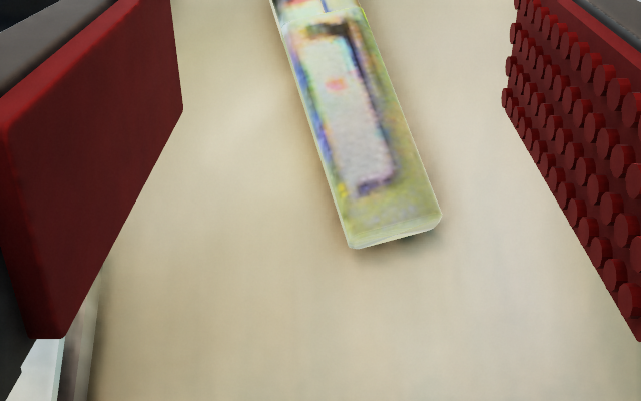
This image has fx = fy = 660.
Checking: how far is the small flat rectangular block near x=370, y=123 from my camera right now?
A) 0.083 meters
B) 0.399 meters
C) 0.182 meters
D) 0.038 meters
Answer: C)
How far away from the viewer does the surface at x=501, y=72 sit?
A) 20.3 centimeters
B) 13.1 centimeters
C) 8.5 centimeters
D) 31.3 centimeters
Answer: A)
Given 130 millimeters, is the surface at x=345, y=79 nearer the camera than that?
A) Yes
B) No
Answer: B)
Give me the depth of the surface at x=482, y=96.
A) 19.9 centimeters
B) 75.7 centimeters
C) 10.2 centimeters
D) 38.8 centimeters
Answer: A)
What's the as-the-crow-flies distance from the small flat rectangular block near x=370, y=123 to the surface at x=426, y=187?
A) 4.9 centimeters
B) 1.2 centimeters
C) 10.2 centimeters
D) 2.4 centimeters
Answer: D)
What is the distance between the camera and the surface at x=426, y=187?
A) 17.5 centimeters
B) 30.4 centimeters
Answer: A)
